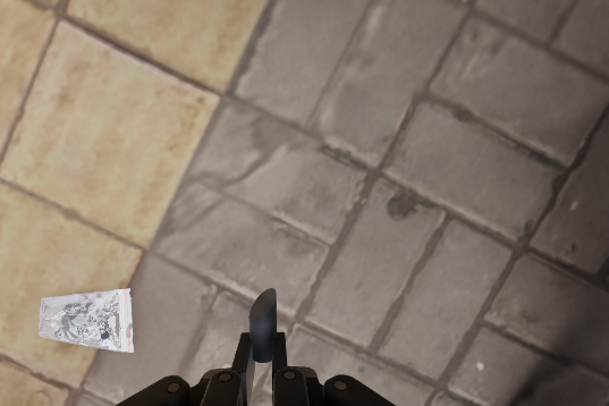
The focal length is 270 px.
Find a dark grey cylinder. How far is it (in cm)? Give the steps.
Location: (265, 310)
Endpoints: (262, 292), (262, 362)
Apparent span = 362 − 292 = 70 px
Real span ≈ 3.5 cm
Distance = focal length × real span ÷ apparent span = 270 × 3.5 ÷ 70 = 13.5 cm
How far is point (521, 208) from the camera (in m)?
0.322
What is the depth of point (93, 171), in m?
0.319
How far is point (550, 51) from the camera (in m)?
0.306
